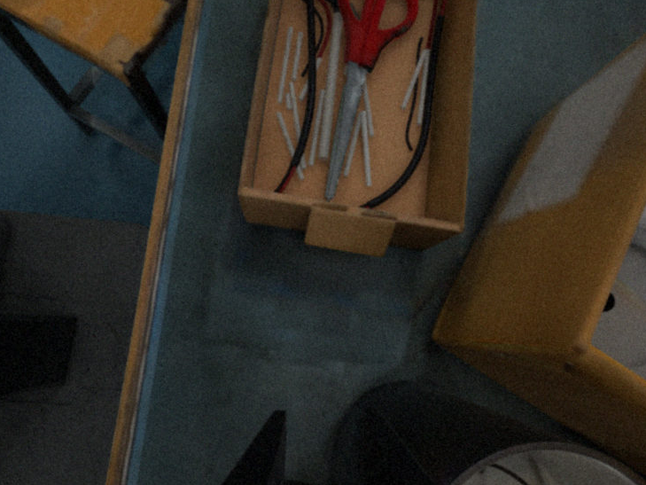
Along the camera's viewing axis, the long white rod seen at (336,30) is 31.4 centimeters out.
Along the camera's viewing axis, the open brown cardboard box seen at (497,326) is 20.1 centimeters out.
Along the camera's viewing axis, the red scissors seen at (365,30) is 30.7 centimeters out.
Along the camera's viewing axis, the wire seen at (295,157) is 29.0 centimeters out.
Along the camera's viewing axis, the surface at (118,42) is 58.0 centimeters out.
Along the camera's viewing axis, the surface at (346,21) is 30.9 centimeters out.
